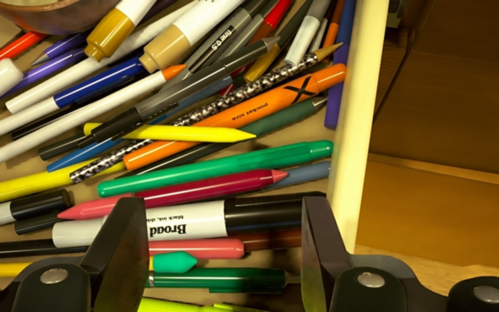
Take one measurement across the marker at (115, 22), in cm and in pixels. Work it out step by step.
True size: about 1.6 cm
Opposite edges: (106, 15), (129, 33)
Size in the image = sqrt((129 - 106)^2 + (33 - 15)^2) = 29 px
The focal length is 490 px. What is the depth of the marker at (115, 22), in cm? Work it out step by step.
Depth = focal length * true size / size in the image = 490 * 1.6 / 29 = 27.0 cm
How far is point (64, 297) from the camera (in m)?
0.081
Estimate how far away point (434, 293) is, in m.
0.090
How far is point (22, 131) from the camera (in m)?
0.295
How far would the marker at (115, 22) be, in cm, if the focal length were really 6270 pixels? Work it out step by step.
Depth = focal length * true size / size in the image = 6270 * 1.6 / 29 = 345.9 cm
